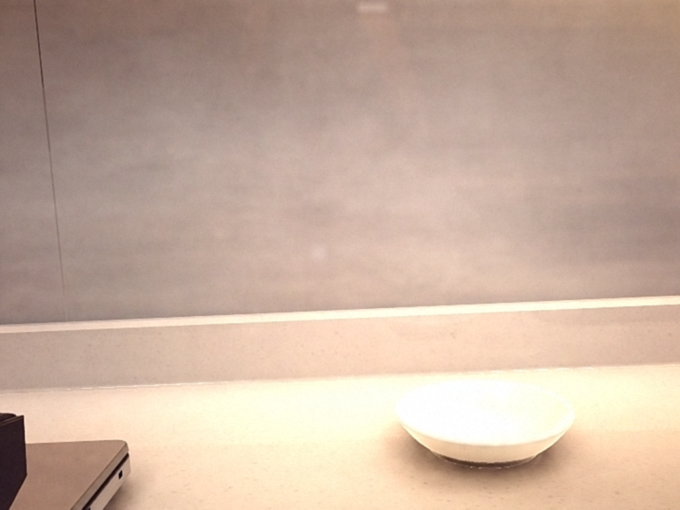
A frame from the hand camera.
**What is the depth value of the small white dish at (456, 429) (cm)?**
about 37.7 cm

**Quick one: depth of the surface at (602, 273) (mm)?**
about 505 mm

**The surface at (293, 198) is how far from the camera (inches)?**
about 19.8 in

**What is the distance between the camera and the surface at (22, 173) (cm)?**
about 50.6 cm

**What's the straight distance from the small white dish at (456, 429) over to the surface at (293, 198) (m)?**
about 0.221 m

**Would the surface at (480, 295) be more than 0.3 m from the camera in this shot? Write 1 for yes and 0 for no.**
1

